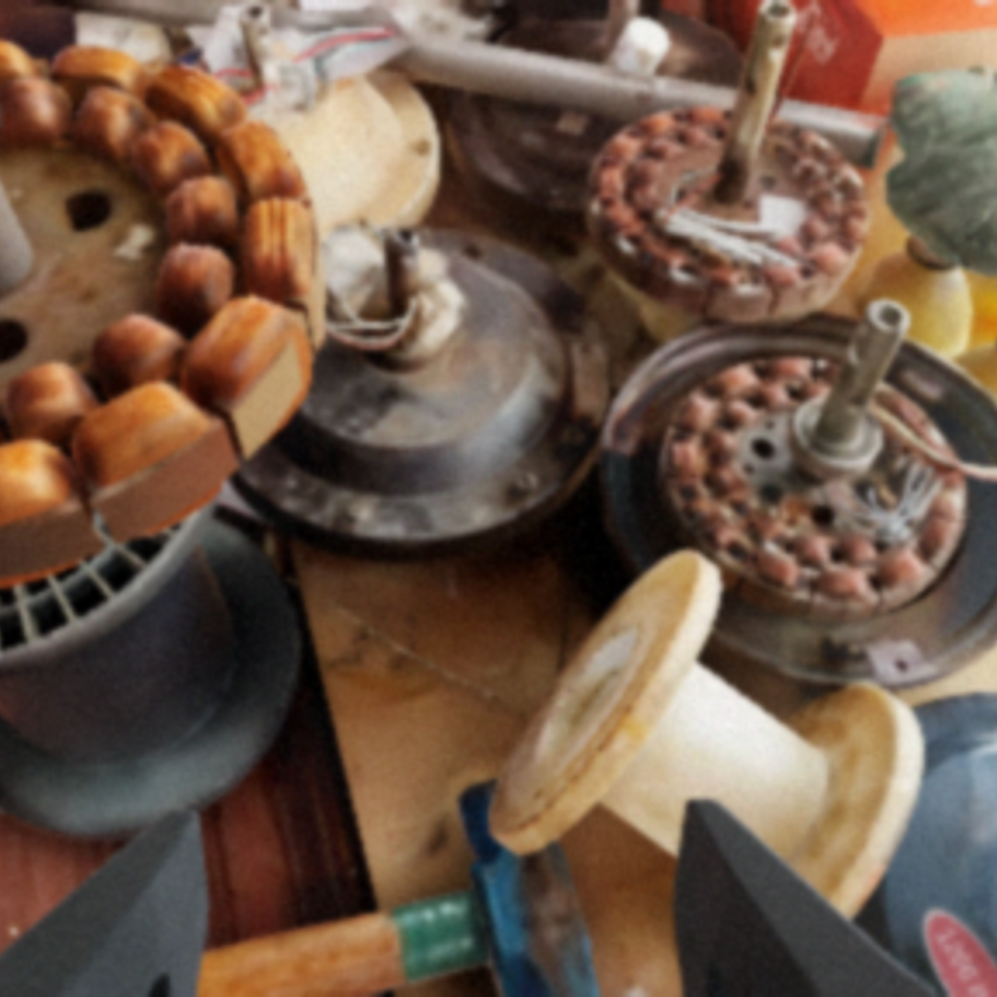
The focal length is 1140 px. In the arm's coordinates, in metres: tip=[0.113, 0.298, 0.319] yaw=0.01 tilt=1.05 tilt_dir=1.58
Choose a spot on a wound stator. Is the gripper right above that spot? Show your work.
Wound stator: at (766, 437)
Spot straight below the gripper: below the picture
Offset right in the picture ≈ 0.131 m
Offset up in the picture ≈ 0.256 m
Picture right, in the arm's axes = (cos(yaw), sin(yaw)) = (cos(0.01), sin(0.01)) = (1.000, 0.010)
Picture up, in the arm's axes = (-sin(yaw), cos(yaw)) = (-0.010, 1.000)
Move = offset right × picture right + offset up × picture up = 0.131 × (1.000, 0.010) + 0.256 × (-0.010, 1.000) = (0.128, 0.257) m
New position = tip + move = (0.113, 0.298) + (0.128, 0.257) = (0.241, 0.555) m
Distance to move = √(0.128² + 0.257²) = 0.287 m
Lined up (within 0.02 m)? 0.287 ≥ 0.02, so no
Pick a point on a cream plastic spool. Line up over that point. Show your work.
Cream plastic spool: at (638, 669)
Spot straight below the gripper: below the picture
Offset right in the picture ≈ 0.060 m
Offset up in the picture ≈ 0.124 m
Picture right, in the arm's axes = (cos(yaw), sin(yaw)) = (cos(0.01), sin(0.01)) = (1.000, 0.010)
Picture up, in the arm's axes = (-sin(yaw), cos(yaw)) = (-0.010, 1.000)
Move = offset right × picture right + offset up × picture up = 0.060 × (1.000, 0.010) + 0.124 × (-0.010, 1.000) = (0.059, 0.125) m
New position = tip + move = (0.113, 0.298) + (0.059, 0.125) = (0.172, 0.423) m
Distance to move = √(0.059² + 0.125²) = 0.138 m
Lined up already (within 0.02 m)? 0.138 ≥ 0.02, so no
